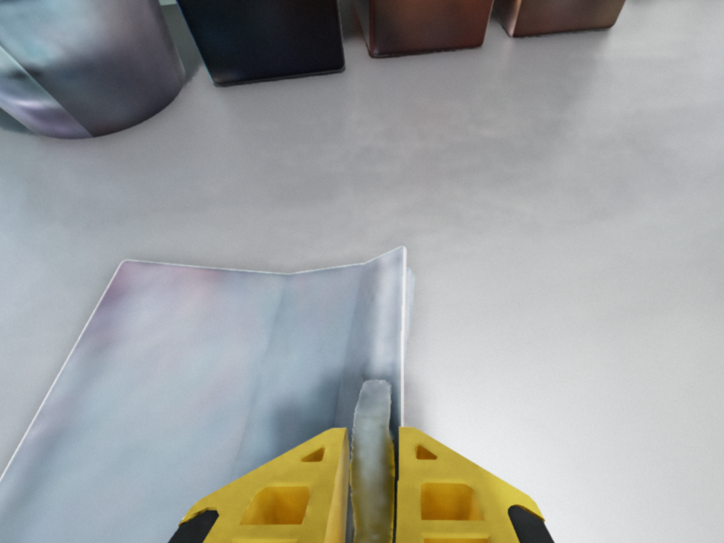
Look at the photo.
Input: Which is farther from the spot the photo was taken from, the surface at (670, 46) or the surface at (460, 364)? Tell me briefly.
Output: I'd go with the surface at (670, 46).
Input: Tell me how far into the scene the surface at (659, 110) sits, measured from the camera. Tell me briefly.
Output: The depth is 223 millimetres.
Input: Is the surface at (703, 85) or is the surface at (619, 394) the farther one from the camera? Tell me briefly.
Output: The surface at (703, 85) is deeper.
